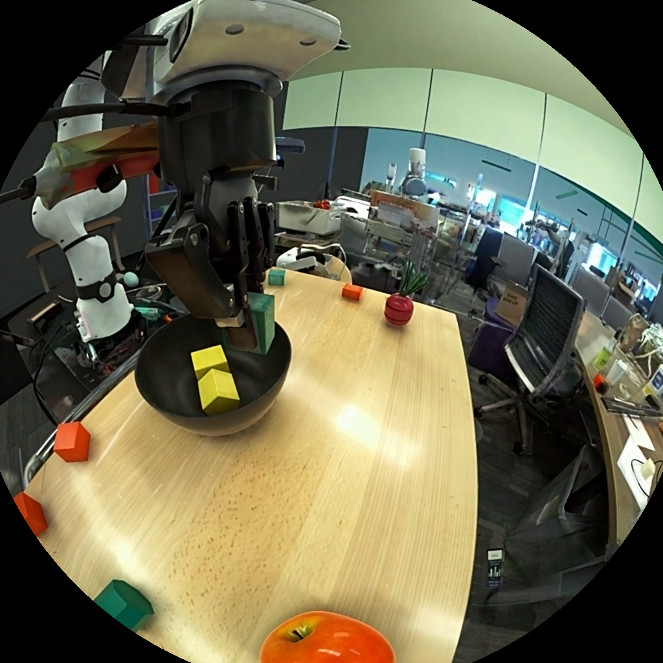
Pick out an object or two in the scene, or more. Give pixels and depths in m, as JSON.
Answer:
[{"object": "red radish", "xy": [394, 304], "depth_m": 0.401}, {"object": "yellow block", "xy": [224, 401], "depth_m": 0.222}, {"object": "red block", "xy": [77, 445], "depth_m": 0.138}, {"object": "green block", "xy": [264, 302], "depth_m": 0.178}, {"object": "white vr headset", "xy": [302, 256], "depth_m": 0.783}]

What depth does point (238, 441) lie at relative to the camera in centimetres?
22.1

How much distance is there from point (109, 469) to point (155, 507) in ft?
0.235

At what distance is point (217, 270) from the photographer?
141 millimetres

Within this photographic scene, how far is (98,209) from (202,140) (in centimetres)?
54.0

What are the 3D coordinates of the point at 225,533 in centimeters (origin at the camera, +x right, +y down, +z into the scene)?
(-8.7, 16.7, 14.4)

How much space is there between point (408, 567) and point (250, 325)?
23.8 centimetres

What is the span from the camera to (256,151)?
0.341ft

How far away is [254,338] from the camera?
17.7 cm

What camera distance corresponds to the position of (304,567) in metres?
0.132

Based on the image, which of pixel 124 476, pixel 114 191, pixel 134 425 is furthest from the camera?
pixel 114 191

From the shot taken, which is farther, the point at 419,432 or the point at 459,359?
the point at 459,359

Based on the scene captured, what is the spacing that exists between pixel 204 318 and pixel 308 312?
0.625 feet

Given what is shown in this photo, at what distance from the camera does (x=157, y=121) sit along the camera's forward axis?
0.078m

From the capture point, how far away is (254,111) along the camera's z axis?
0.090 m

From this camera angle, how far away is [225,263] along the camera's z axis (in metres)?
0.139

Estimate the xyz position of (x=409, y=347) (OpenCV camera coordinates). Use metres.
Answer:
(0.126, 0.026, 0.387)

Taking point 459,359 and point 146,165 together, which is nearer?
point 146,165
